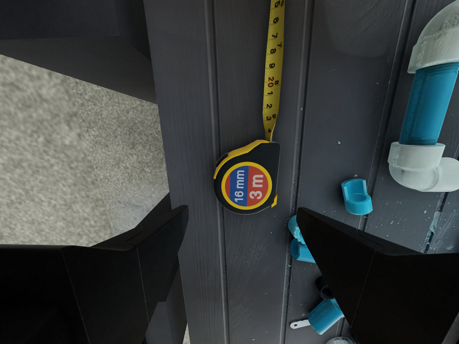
What is the lateral distance, with direction, from the gripper tips to the blue pipe assembly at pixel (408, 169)? [cm] Roughly is fine. Number only. Count right as positive. Answer: +14
Please estimate the fingertips' distance from the spot at pixel (398, 242). [cm] Roughly is fine. Number only. Answer: 21
How far must the end effector move forward until its tips are level with the tape measure seen at (245, 182)? [cm] Roughly is fine. Number only. Answer: 3
Vertical misalignment, gripper frame, to the blue pipe assembly: how much and which way? [cm] Roughly is fine. Number only. Use signs: + is up. Answer: +2
Which way should the end effector shift to line up with the spot at pixel (265, 323), left or right? Answer: right
How far laterally do the gripper fingers have to travel to be aligned with the spot at pixel (104, 36)? [cm] Roughly is fine. Number only. Count right as positive. Answer: -12
How far should the fingers shift up or down, in the wrist frame, to be in line with the spot at pixel (265, 323)? [cm] Roughly is fine. Number only. Positive means up. Answer: -20
